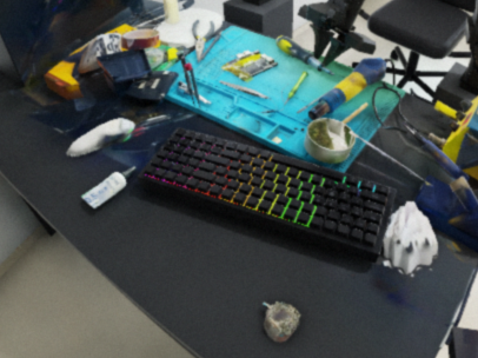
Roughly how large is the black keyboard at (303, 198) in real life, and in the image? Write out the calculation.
Physical size ~ 37.0 cm
Edge pixels: (157, 151), (387, 226)
Size in the image = sqrt((387 - 157)**2 + (226 - 151)**2) = 242 px
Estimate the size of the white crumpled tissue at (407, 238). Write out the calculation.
Physical size ~ 9.0 cm
Edge pixels: (389, 217), (429, 264)
Size in the image = sqrt((429 - 389)**2 + (264 - 217)**2) = 62 px
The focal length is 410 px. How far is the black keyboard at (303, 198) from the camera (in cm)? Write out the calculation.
Distance = focal length * physical size / size in the image = 410 * 37.0 / 242 = 62.7 cm
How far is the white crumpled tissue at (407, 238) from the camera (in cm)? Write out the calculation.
Distance = focal length * physical size / size in the image = 410 * 9.0 / 62 = 59.5 cm
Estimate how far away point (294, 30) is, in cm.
203.0
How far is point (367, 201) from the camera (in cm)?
57.7
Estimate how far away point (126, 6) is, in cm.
94.7
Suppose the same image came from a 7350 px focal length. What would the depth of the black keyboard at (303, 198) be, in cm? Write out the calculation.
Distance = focal length * physical size / size in the image = 7350 * 37.0 / 242 = 1123.8 cm
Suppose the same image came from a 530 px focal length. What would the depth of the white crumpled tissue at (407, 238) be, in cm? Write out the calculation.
Distance = focal length * physical size / size in the image = 530 * 9.0 / 62 = 76.9 cm
